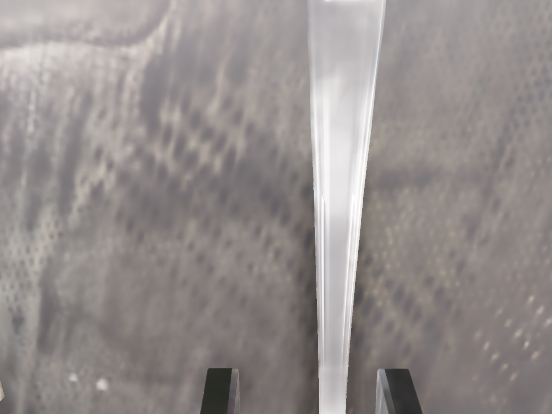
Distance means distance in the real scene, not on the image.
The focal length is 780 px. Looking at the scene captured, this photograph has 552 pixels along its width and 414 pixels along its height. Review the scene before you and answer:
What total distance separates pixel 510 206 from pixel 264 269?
6.1 centimetres

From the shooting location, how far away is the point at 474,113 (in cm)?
18.0

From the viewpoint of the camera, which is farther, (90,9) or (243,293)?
(243,293)

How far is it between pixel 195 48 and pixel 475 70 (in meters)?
0.063

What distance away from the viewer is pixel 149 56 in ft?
0.581

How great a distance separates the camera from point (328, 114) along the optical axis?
18.0 cm

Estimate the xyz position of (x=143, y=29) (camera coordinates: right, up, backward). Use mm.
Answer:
(-30, 40, -175)

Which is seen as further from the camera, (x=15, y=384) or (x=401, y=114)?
(x=15, y=384)

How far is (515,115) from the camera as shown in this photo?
180 mm

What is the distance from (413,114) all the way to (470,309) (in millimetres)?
52

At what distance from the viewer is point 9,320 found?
198 millimetres

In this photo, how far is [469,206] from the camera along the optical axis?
0.613 ft

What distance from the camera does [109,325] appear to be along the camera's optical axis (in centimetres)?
19.8

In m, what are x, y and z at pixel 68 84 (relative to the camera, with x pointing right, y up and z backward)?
(-0.047, 0.028, -0.179)

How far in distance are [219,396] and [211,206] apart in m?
0.049

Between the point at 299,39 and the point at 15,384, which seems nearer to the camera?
the point at 299,39

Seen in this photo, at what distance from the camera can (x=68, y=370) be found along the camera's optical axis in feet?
0.663
